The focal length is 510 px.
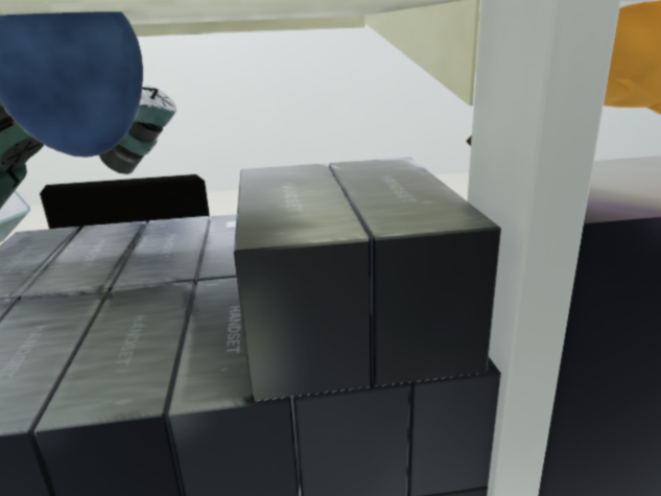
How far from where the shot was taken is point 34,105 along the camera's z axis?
28.7 cm

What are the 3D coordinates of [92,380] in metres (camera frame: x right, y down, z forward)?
(-0.154, 0.086, 0.329)

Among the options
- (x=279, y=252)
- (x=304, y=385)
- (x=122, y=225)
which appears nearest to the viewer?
(x=279, y=252)

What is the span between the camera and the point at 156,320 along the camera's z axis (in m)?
0.396

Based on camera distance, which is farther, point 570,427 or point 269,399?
point 570,427

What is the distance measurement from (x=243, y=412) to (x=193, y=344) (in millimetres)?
81

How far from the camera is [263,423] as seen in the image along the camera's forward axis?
1.015 ft

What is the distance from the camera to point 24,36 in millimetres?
276

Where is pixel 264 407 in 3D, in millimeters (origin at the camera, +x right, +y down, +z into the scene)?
(-39, 96, 305)

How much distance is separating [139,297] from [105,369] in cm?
10.1

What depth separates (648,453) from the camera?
37.1cm

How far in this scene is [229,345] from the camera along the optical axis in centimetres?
36.1

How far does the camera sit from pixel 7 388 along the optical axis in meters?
0.324

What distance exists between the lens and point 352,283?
281mm

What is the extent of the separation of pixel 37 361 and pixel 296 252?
21.5 cm

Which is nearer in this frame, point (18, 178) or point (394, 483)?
point (394, 483)

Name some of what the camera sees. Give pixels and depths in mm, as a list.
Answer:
- dark grey box [97,249]: 535 mm
- black box [429,332]: 301 mm

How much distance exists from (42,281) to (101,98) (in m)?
0.249
